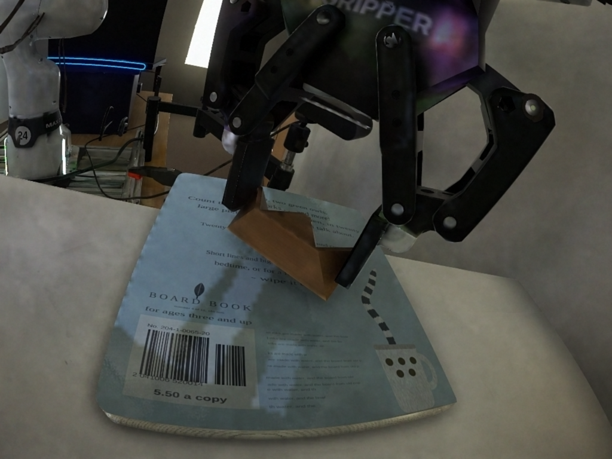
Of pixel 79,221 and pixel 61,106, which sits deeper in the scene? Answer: Pixel 61,106
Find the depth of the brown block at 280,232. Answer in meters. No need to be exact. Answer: 0.13 metres
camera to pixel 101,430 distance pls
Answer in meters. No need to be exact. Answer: 0.07 metres
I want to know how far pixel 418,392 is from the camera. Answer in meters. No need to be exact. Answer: 0.11 metres
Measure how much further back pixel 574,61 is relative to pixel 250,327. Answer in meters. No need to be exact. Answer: 0.11 metres
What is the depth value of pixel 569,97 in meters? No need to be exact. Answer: 0.24 metres
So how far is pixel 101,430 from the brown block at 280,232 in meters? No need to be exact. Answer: 0.11 metres
